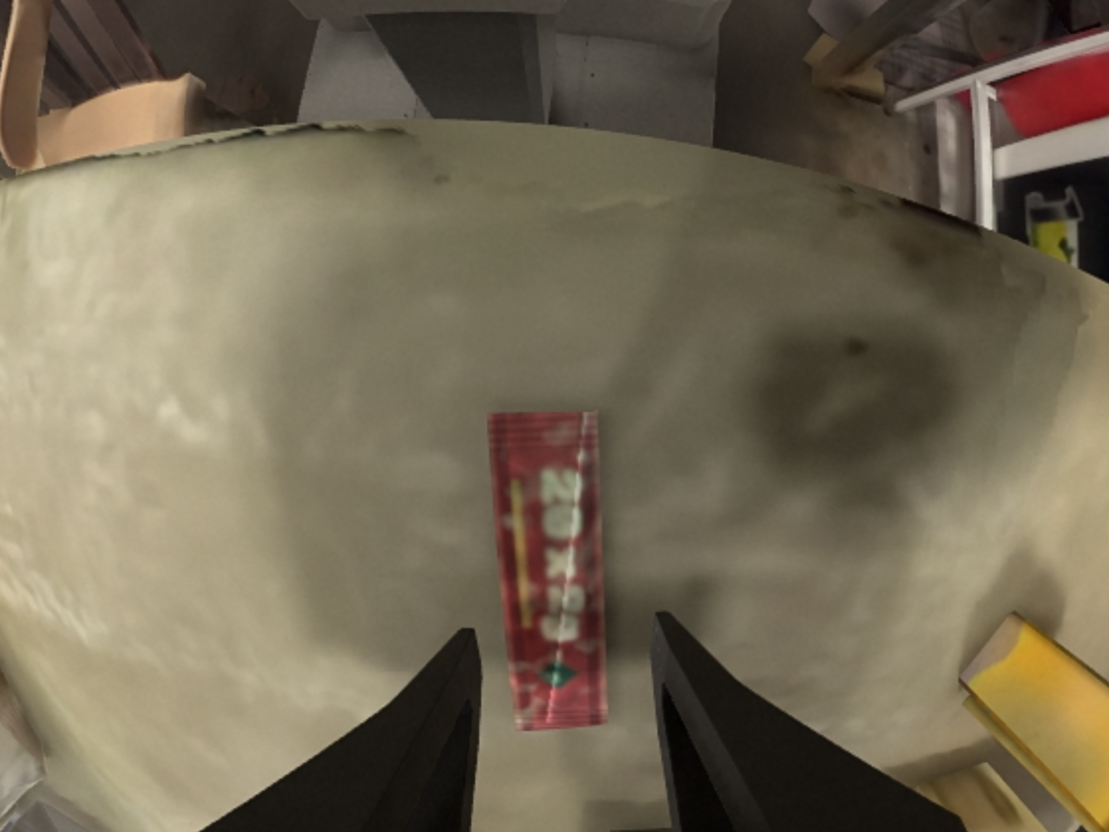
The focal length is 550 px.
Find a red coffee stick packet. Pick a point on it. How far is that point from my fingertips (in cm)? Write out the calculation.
Where the fingertips would meet: at (564, 642), depth ≈ 10.9 cm
Red coffee stick packet: at (527, 496), depth ≈ 12.0 cm
Forward = object depth - fingertip depth = 12.0 - 10.9 = 1.1 cm
Right of the fingertips ≈ -0.8 cm
Down from the fingertips ≈ -3.0 cm
Straight-line distance = sqrt(forward^2 + right^2 + down^2) = sqrt(1.1^2 + (-0.8)^2 + (-3.0)^2) = 3.3 cm
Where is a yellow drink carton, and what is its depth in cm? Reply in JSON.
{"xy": [1070, 745], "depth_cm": 8.8}
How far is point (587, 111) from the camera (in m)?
0.546
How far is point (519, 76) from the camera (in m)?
0.375
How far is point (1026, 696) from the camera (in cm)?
11.2
